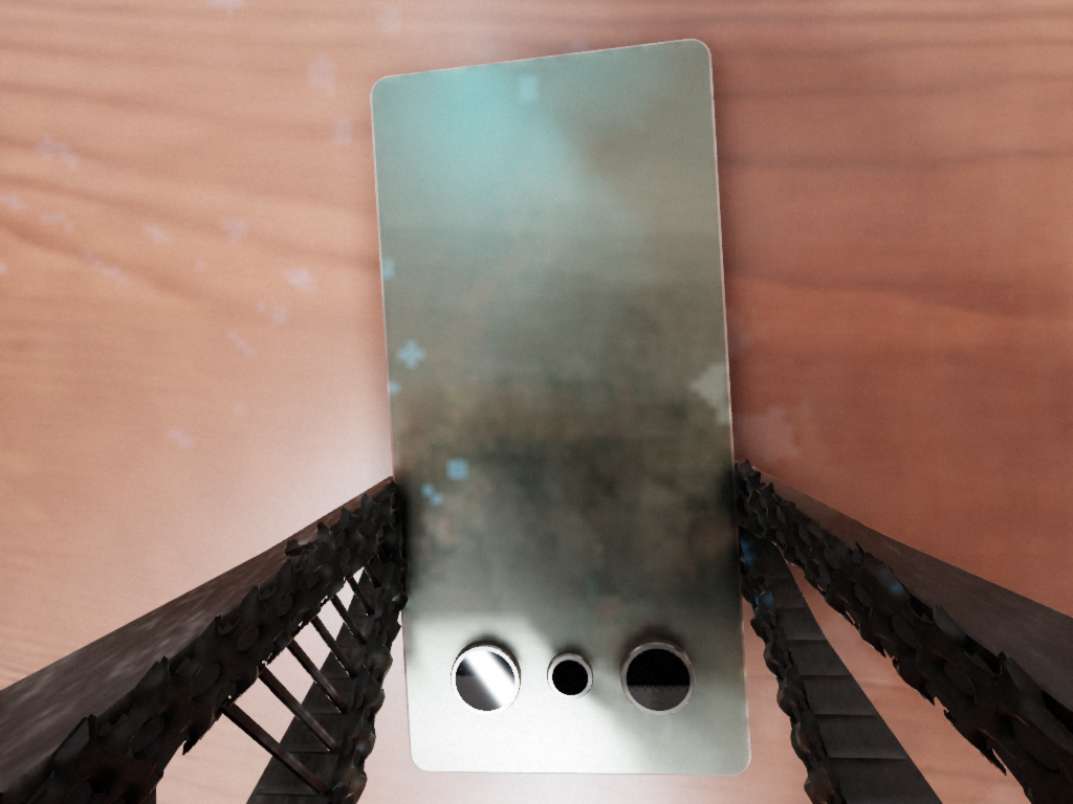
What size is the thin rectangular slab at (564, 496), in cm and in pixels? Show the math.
Physical span ≈ 16.2 cm
Edge pixels: (539, 57), (580, 773)
Span in the image = √((580 − 539)² + (773 − 57)²) = 717 px
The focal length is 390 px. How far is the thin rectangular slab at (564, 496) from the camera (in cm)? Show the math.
Depth = focal length × physical span / span in the image = 390 × 16.2 / 717 = 8.8 cm
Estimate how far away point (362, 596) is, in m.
0.076
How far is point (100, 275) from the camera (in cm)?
11.8
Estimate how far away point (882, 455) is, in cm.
9.9
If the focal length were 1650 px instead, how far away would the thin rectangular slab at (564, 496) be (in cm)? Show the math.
Depth = focal length × physical span / span in the image = 1650 × 16.2 / 717 = 37.3 cm
